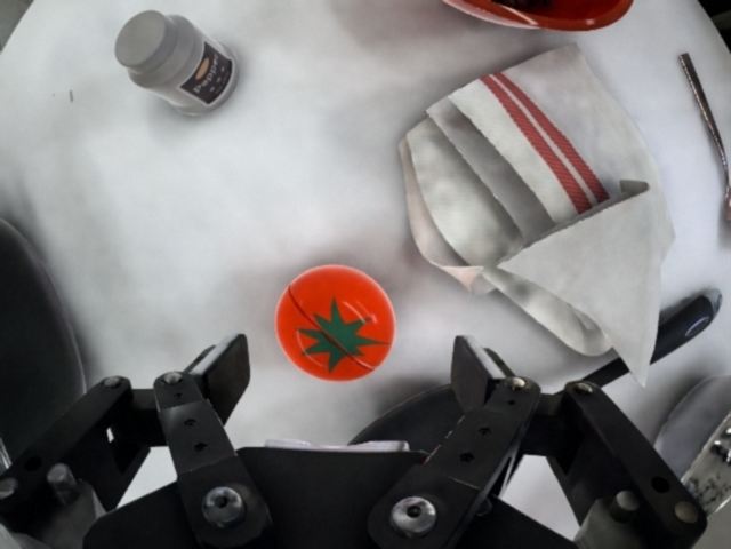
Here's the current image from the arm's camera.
In this picture, how far from the camera is the pepper shaker seen at (x=160, y=42)?

around 4.0 in

In this picture, how far from the camera is the red tomato seen at (x=345, y=320)?

around 6.1 in

In this picture, how far from the camera is the metal spoon seen at (x=692, y=73)?

around 6.2 in

In this picture, how far from the camera is the spot at (x=509, y=236)?

around 6.8 in

